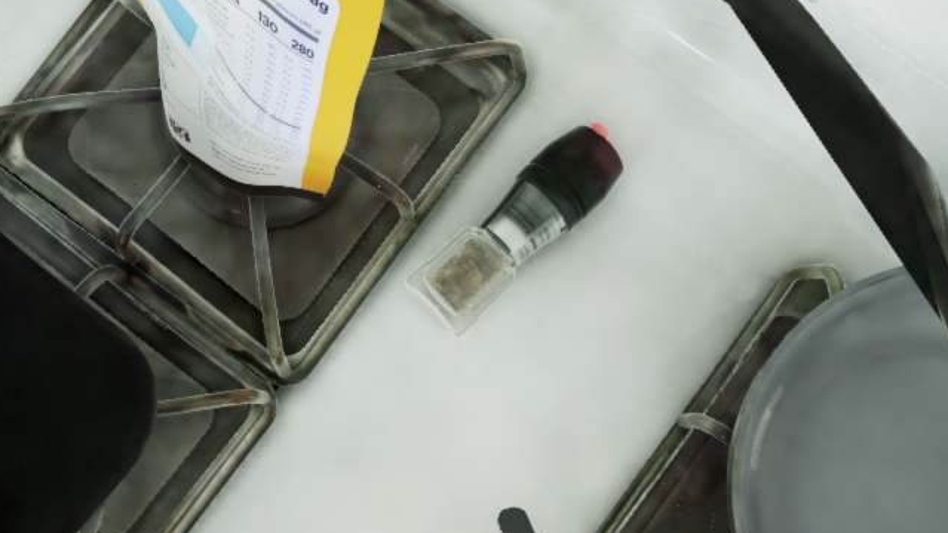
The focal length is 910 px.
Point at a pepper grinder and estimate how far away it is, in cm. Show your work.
Pixel: (554, 171)
Opposite edges: (427, 313), (608, 141)
Apparent size = √((608 - 427)² + (313 - 141)²) = 250 px
Real size ≈ 12.2 cm
Depth = focal length × real size / apparent size = 910 × 12.2 / 250 = 44.4 cm
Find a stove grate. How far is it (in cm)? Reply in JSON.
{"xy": [126, 262], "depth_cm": 48.4}
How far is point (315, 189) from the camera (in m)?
0.436
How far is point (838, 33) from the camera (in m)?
0.423
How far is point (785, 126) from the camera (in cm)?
47.9
